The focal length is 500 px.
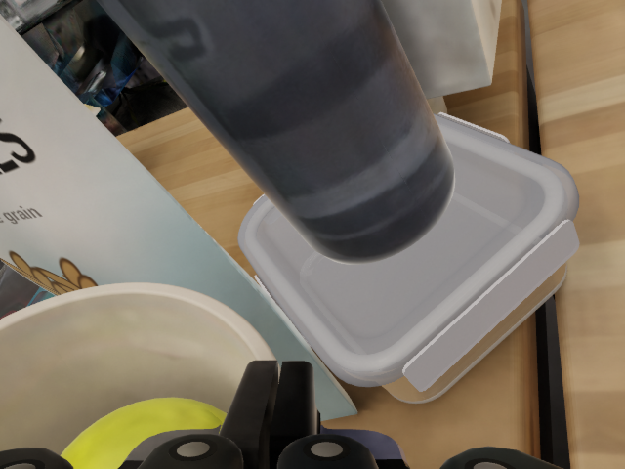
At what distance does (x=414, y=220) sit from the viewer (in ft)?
0.755

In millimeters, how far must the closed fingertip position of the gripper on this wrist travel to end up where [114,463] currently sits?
39

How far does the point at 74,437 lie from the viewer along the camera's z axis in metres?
0.157

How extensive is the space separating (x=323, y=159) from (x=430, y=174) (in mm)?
56

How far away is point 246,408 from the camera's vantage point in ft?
0.259

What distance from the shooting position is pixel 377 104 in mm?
194

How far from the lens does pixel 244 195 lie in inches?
18.61

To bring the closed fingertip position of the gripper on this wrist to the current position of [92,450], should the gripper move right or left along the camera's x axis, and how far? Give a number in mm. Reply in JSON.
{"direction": "left", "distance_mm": 43}

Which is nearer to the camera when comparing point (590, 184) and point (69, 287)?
point (69, 287)

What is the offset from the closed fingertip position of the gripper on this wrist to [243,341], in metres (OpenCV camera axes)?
(-0.010, -0.012, 0.012)

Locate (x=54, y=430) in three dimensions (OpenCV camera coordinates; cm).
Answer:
(-7.8, 5.9, 15.1)

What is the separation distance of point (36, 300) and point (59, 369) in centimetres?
34.7

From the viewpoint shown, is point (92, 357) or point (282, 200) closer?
point (92, 357)

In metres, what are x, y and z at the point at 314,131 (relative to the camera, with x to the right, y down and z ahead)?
(0.001, -0.039, 0.189)

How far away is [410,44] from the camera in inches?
10.97

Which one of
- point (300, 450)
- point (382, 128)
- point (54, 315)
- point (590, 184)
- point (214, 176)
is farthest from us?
point (214, 176)

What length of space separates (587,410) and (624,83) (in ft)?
0.703

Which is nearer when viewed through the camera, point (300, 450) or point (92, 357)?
point (300, 450)

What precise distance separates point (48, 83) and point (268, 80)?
6.8 cm

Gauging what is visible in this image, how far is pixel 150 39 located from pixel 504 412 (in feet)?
0.706

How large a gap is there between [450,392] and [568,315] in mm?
69

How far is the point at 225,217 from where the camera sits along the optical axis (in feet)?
1.532

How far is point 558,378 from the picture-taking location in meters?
1.157

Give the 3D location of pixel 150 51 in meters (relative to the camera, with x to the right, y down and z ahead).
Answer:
(-0.057, -0.064, 0.176)

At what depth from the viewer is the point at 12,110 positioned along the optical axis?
0.487 feet

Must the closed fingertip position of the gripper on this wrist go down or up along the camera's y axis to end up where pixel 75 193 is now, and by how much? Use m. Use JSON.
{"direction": "up", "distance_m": 0.051}

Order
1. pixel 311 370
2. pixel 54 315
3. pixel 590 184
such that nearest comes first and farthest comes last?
1. pixel 311 370
2. pixel 54 315
3. pixel 590 184
